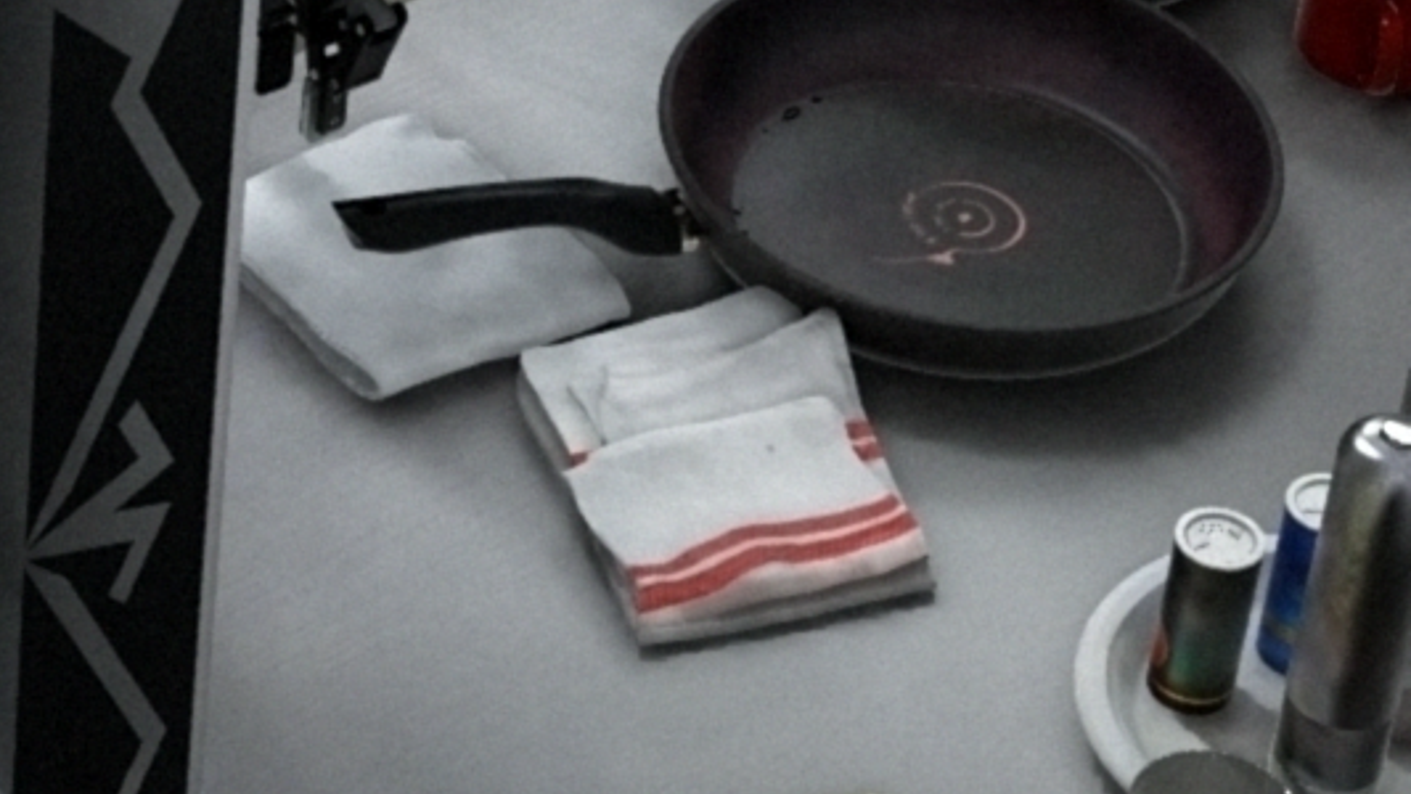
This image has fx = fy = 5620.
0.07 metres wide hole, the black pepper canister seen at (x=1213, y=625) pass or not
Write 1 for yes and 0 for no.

1

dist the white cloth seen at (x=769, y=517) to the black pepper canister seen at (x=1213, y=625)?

The segment joining the white cloth seen at (x=769, y=517) and the black pepper canister seen at (x=1213, y=625) has a length of 0.21 metres.

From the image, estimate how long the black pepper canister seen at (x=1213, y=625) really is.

At its longest, the black pepper canister seen at (x=1213, y=625) measures roughly 0.10 metres.

